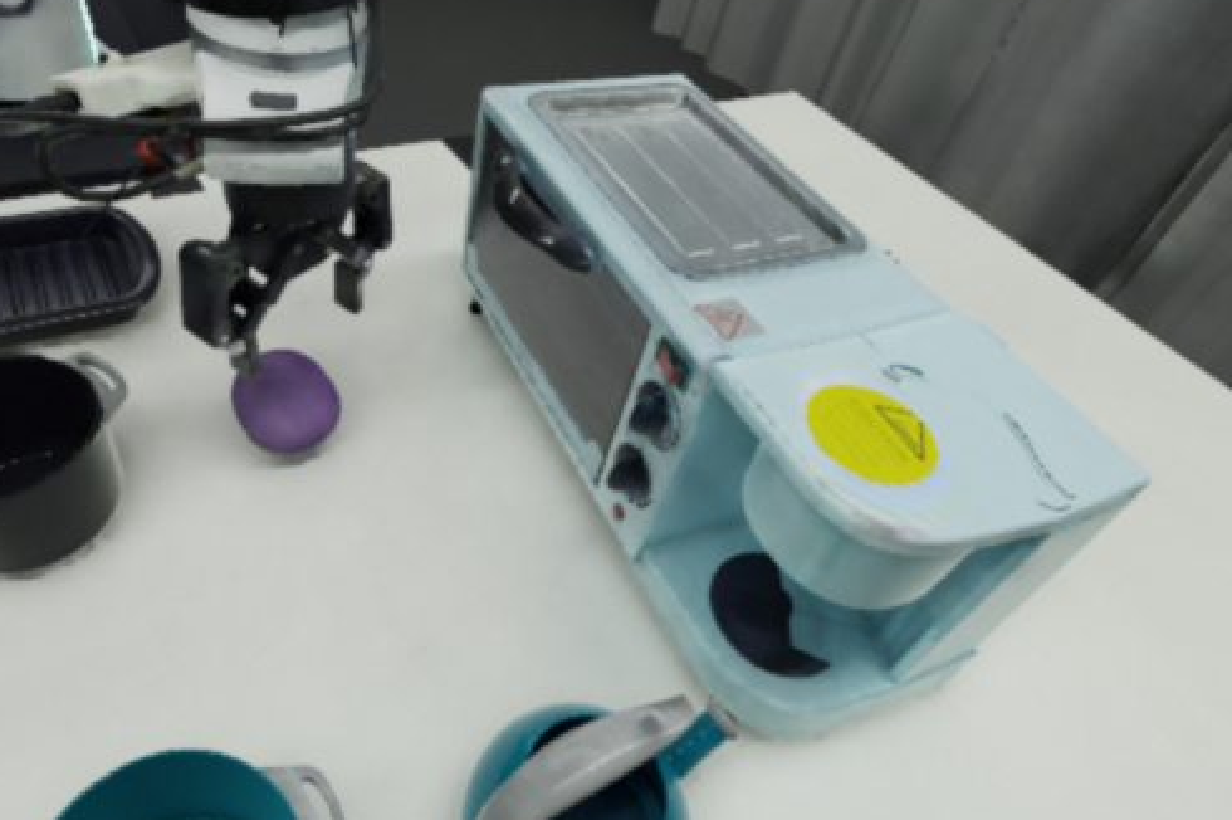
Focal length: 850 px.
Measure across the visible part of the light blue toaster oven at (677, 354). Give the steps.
Physical span ≈ 46.2 cm
Opposite edges: (472, 167), (987, 636)
Span in pixels = sqrt((987 - 472)^2 + (636 - 167)^2) = 697 px
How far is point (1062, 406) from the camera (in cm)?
44.3
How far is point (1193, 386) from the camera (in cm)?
82.7
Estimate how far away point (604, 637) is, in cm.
54.1
